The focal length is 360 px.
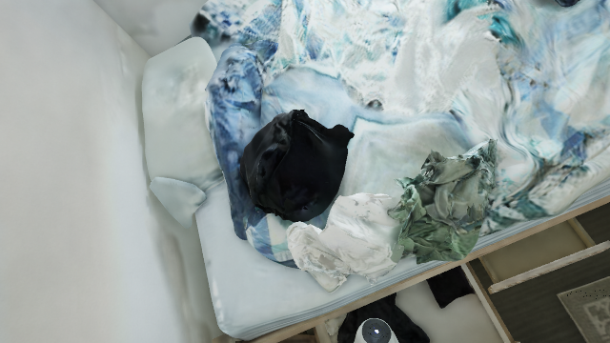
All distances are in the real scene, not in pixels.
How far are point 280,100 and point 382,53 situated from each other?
36.6cm

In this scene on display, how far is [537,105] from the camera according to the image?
36.27 inches

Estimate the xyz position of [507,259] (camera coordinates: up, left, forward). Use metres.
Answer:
(-0.317, -0.729, 1.280)

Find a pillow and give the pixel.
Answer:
(193, 64)

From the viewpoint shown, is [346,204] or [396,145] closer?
[346,204]

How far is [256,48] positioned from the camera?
4.382ft

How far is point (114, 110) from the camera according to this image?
4.029ft

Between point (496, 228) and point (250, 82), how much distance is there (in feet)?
2.858

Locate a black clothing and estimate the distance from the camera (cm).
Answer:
(282, 154), 98.8 cm

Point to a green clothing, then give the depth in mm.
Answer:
(437, 191), 801 mm

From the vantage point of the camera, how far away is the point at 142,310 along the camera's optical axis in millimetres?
910

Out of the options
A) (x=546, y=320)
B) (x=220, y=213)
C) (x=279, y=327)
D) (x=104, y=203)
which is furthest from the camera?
(x=546, y=320)

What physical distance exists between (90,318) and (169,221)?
47.8 cm

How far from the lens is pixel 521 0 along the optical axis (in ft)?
3.510

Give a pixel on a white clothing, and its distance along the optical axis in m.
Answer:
(351,230), 0.823 m

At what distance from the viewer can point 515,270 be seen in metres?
1.259

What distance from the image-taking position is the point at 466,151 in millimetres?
884

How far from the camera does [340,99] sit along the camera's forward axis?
1.122 meters

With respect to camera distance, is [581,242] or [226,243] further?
[581,242]

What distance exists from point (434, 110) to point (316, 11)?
638 millimetres

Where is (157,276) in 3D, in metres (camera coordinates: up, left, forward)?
(-0.304, 0.425, 1.026)
